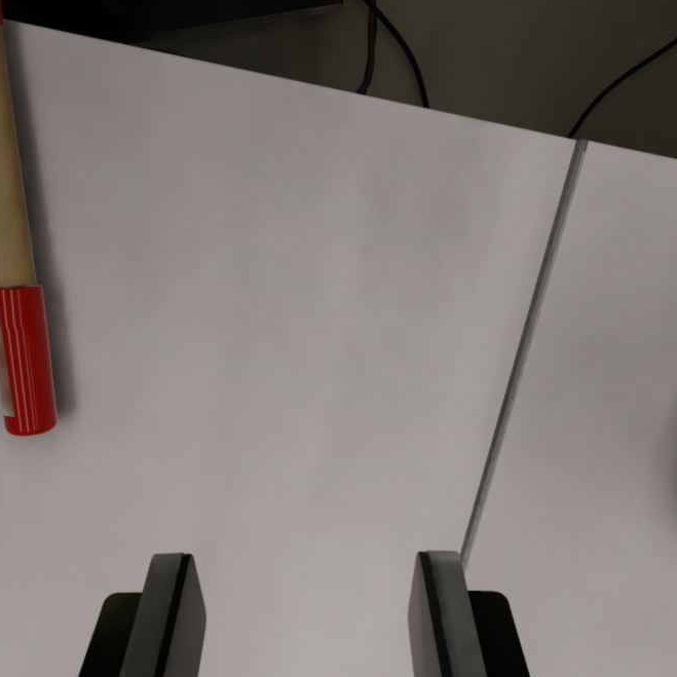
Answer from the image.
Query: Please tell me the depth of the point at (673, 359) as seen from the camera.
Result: I'd estimate 20.1 cm.
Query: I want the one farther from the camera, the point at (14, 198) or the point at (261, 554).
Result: The point at (261, 554), by depth.
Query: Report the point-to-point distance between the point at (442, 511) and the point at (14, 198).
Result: I'd say 17.1 cm.
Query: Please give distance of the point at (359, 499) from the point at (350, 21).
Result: Around 82.7 cm, point to point.
